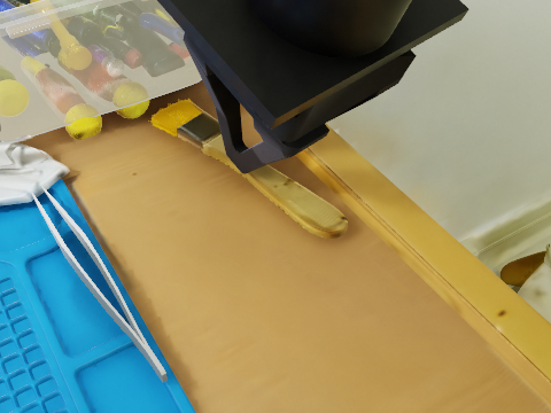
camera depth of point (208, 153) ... 32.0cm
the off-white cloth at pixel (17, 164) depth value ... 29.9cm
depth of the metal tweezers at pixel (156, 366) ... 22.4cm
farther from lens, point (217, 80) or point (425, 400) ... point (217, 80)
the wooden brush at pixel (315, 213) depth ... 28.6cm
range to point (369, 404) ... 22.6cm
